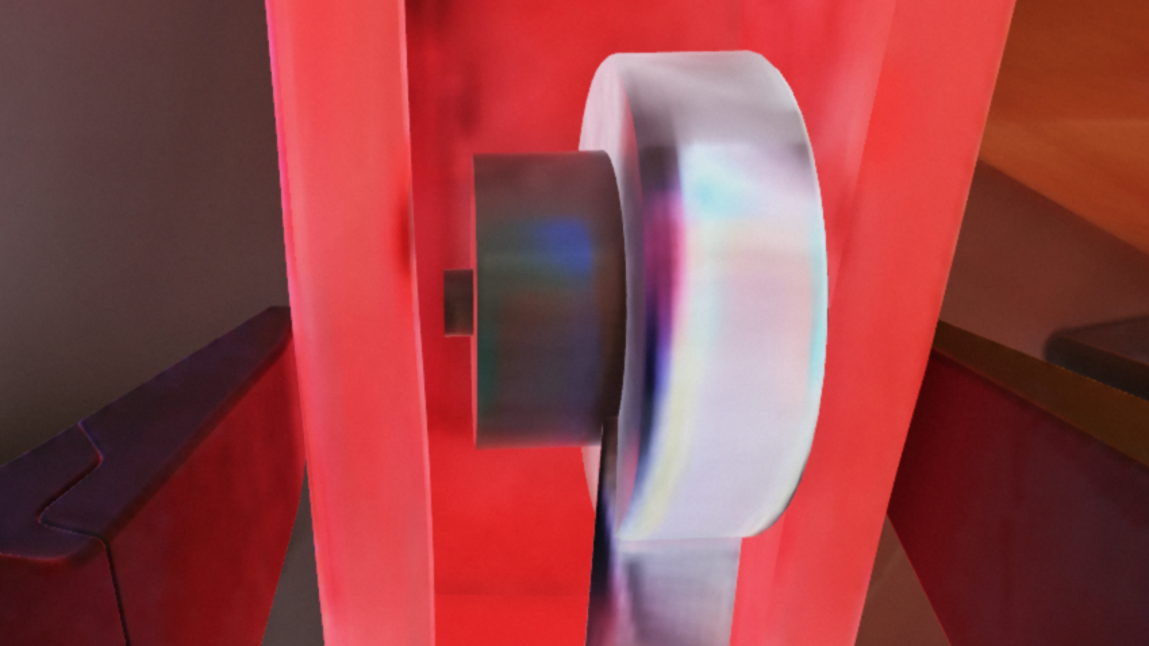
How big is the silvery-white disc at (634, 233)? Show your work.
Actual size ≈ 3.7 cm
Endpoints: (631, 52), (641, 540)
Size in pixels = √((641 − 631)² + (540 − 52)²) = 488 px
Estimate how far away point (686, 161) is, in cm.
6.9
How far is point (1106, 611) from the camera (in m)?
0.07
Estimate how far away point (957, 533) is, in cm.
9.0
